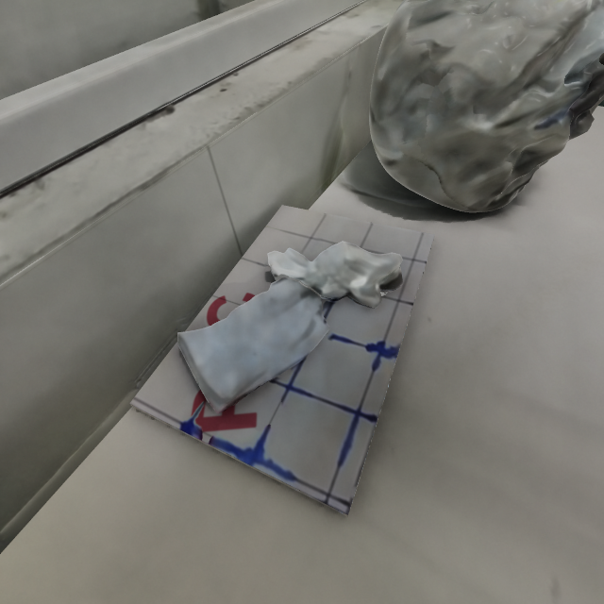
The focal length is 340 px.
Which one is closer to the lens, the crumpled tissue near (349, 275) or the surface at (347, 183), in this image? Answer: The crumpled tissue near (349, 275).
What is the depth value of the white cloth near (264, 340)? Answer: 15.5 cm.
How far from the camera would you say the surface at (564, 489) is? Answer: 11.5 cm.
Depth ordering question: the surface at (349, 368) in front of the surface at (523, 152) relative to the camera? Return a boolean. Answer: True
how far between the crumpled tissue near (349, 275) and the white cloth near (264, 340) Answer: 5.3 cm.
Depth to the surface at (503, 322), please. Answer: 16.0 cm.
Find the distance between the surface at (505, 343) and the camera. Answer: 15.3 cm.
